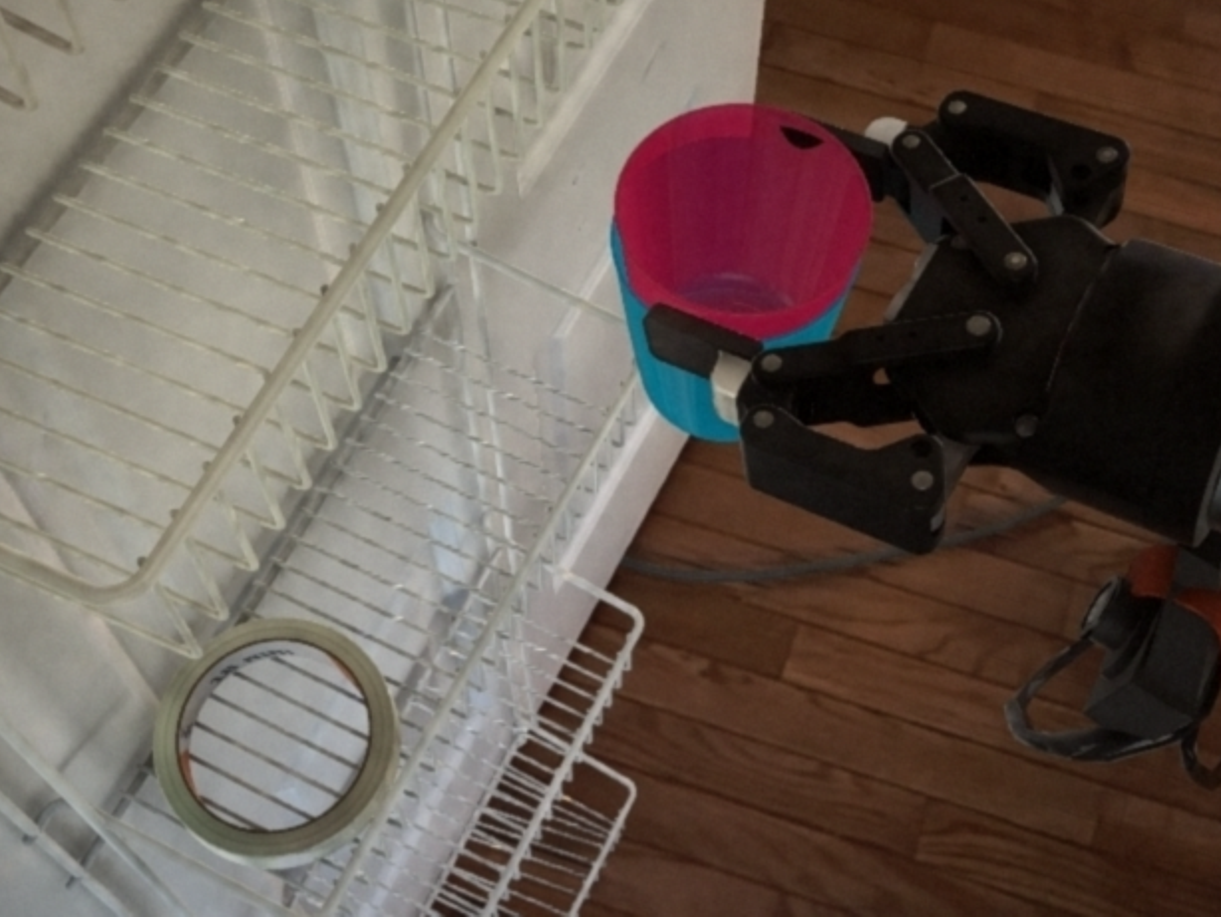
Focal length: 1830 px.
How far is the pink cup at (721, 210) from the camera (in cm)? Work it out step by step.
Actual size ~ 7.8 cm
Edges: (618, 180), (862, 251)
Apparent size = sqrt((862 - 618)**2 + (251 - 180)**2) = 254 px
Depth = focal length * actual size / apparent size = 1830 * 7.8 / 254 = 56.2 cm
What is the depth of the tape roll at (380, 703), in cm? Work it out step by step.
Actual size ~ 9.8 cm
Edges: (165, 799), (387, 687)
Apparent size = sqrt((387 - 165)**2 + (799 - 687)**2) = 249 px
Depth = focal length * actual size / apparent size = 1830 * 9.8 / 249 = 72.0 cm
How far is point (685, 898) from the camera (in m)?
1.501
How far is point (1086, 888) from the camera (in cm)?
150.4
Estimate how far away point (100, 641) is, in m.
0.693
